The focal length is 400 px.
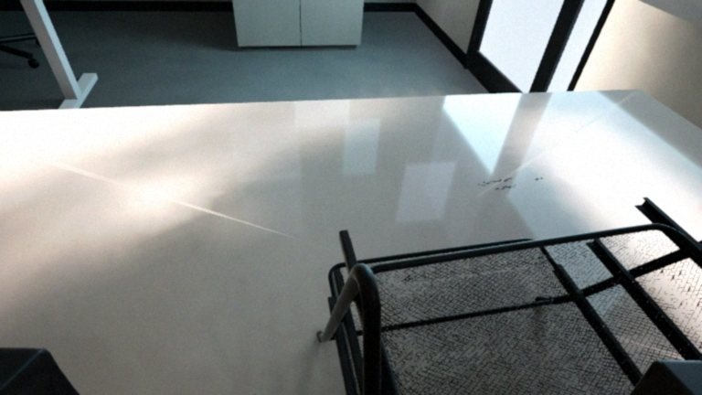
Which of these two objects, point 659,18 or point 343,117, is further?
point 659,18

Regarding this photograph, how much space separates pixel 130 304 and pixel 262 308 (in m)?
0.162

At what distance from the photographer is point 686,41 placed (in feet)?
4.448

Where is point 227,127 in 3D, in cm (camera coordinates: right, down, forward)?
(-24.8, -14.0, 79.6)

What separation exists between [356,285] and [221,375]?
0.295 m

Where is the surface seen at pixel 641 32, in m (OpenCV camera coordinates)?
(1.109, -0.630, 1.520)

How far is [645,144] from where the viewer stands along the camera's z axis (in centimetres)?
84.0

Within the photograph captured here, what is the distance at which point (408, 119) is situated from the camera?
0.860m

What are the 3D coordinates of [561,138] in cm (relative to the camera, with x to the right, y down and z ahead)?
(44.4, -12.4, 83.7)

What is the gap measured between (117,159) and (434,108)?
2.129ft

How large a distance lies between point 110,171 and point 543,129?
85.2cm

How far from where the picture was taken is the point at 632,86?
1.576m

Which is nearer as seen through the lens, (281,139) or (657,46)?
(281,139)

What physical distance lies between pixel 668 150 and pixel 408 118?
0.542 meters

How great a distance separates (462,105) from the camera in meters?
0.921

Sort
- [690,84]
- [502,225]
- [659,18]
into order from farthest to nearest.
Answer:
1. [659,18]
2. [690,84]
3. [502,225]

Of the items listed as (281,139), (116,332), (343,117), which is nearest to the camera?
(116,332)

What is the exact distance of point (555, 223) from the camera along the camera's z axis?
0.642 meters

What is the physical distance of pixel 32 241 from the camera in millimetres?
553

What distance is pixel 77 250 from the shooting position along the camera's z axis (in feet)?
1.791

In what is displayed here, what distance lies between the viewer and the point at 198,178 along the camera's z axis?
67.4 centimetres

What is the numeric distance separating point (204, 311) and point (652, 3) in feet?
5.874

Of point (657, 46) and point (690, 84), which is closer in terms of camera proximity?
point (690, 84)
